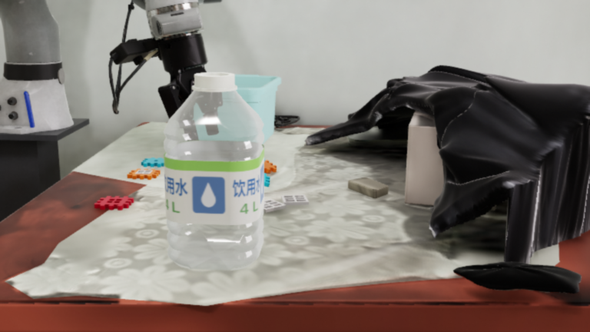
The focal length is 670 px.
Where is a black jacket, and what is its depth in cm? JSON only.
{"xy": [485, 121], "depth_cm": 86.4}
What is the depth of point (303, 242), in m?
0.827
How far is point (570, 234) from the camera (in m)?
0.845
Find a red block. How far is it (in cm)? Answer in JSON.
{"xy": [125, 201], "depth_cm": 96.1}
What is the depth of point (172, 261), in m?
0.761
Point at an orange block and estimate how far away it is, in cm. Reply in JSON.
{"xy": [142, 174], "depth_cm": 111.3}
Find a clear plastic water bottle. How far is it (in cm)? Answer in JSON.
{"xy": [207, 172], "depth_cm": 70.4}
